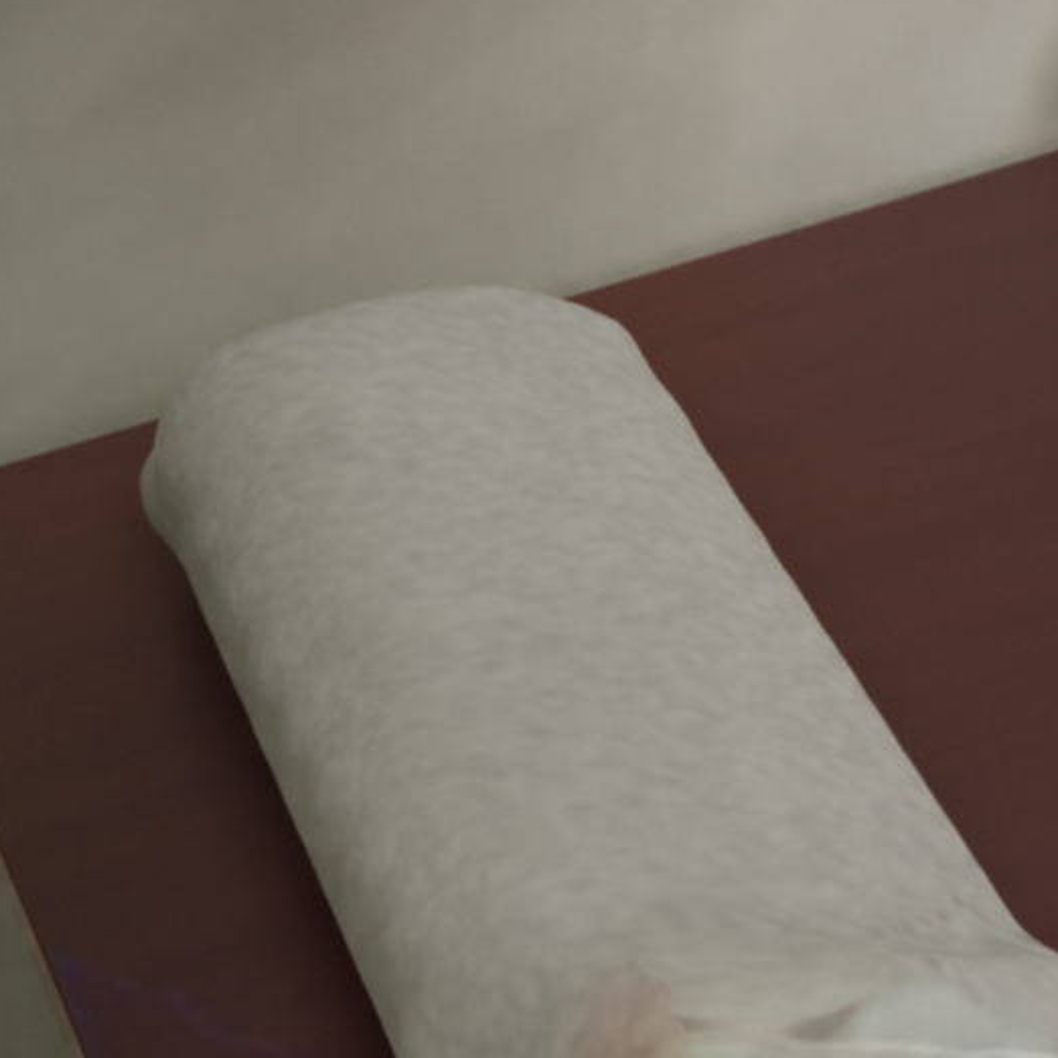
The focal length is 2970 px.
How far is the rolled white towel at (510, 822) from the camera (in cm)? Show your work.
True size ≈ 12.5 cm
Endpoints: (346, 942), (808, 605)
Size in the image = √((808 - 346)² + (942 - 605)²) = 572 px
Depth = focal length · true size / size in the image = 2970 · 12.5 / 572 = 64.9 cm
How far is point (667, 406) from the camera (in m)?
0.729
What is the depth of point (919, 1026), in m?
0.531
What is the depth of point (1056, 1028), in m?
0.538
